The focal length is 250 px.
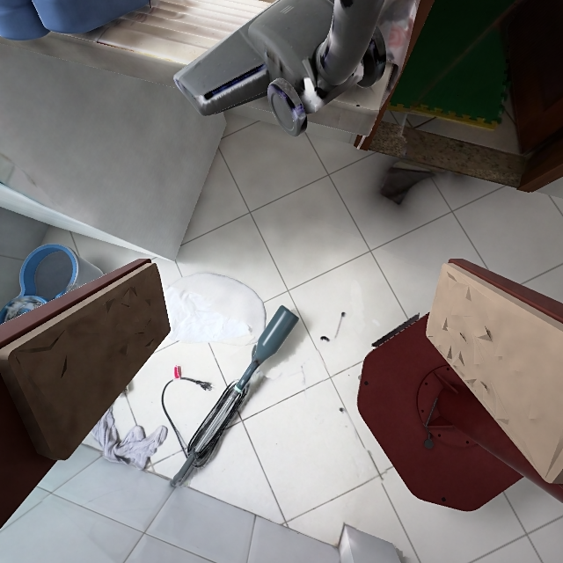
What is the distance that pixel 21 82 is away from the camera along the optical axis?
45.2cm

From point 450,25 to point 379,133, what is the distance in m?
0.683

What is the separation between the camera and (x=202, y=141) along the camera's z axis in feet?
3.504

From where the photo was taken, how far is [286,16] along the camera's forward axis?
0.819 feet

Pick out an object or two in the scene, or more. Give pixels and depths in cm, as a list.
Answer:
- white floor cloth (237, 317): 109.4 cm
- dark teal vacuum (284, 327): 99.3 cm
- grey rag (128, 448): 105.6 cm

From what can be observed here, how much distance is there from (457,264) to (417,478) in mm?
1043

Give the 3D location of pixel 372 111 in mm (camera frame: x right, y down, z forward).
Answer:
(108, -203, 298)

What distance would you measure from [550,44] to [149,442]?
234.5 centimetres

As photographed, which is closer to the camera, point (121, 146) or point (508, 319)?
point (508, 319)

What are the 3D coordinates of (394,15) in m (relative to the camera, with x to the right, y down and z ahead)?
(0.135, -0.318, 0.300)

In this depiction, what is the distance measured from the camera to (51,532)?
28.54 inches

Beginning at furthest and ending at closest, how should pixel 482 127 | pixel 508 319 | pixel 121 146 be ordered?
pixel 482 127 > pixel 121 146 > pixel 508 319

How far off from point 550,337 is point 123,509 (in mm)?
1270

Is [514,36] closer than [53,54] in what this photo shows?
No

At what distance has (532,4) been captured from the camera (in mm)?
1104

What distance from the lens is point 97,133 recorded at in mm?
615

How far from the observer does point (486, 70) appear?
1211 millimetres

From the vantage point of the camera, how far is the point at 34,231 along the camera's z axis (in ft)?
3.869
